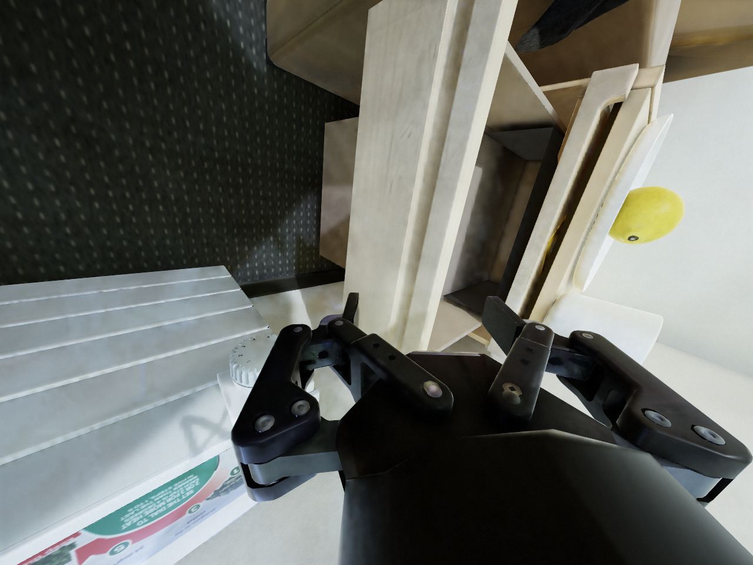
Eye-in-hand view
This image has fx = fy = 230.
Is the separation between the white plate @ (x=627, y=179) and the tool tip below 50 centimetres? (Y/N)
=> Y.
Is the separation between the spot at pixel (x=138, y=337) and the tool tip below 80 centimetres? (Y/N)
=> Y.
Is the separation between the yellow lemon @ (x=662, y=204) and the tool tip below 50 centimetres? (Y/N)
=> Y.
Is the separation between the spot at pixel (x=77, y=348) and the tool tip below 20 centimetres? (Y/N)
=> N.
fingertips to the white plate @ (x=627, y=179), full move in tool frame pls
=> Right: 26.7 centimetres; up: 8.6 centimetres; forward: 15.3 centimetres.
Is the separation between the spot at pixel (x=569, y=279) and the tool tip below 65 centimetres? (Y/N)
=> Y.
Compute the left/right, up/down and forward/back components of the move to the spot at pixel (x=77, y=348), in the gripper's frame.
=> Left: 36.6 centimetres; down: 9.0 centimetres; forward: 4.8 centimetres.
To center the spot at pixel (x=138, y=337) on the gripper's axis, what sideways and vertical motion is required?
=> Left: 32.8 centimetres; down: 9.5 centimetres.
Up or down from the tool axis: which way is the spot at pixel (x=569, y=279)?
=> Down.
